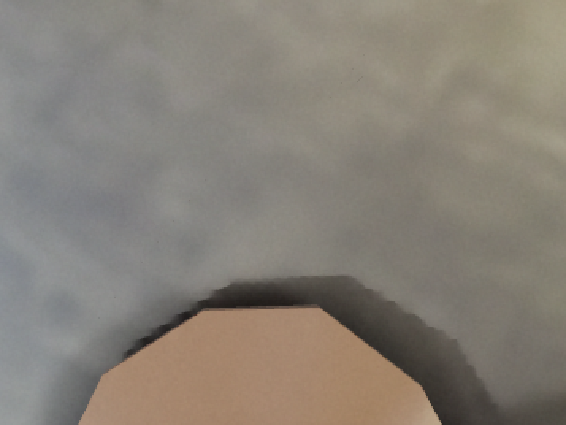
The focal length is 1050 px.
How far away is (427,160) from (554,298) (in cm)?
2.9

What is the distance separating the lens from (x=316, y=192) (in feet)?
0.523

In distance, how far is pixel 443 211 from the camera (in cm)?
16.1

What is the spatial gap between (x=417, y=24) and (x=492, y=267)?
3.9 centimetres

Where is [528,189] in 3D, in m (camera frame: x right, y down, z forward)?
(0.037, -0.004, 0.161)

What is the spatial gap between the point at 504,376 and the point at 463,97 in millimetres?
44

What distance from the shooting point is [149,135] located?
0.156m

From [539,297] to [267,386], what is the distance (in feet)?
0.147

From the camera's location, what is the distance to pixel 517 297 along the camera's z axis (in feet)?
0.538

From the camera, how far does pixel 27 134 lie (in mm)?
155

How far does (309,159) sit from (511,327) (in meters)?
0.041

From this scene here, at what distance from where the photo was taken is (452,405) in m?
0.167

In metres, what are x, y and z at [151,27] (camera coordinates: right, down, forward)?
(-0.019, -0.027, 0.154)

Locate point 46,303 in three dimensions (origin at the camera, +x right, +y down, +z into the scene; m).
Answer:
(-0.036, 0.014, 0.160)

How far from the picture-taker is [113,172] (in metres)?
0.157

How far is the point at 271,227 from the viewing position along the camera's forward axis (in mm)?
160

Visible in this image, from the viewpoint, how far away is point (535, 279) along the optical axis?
164 millimetres

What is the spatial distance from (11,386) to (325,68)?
0.069 m
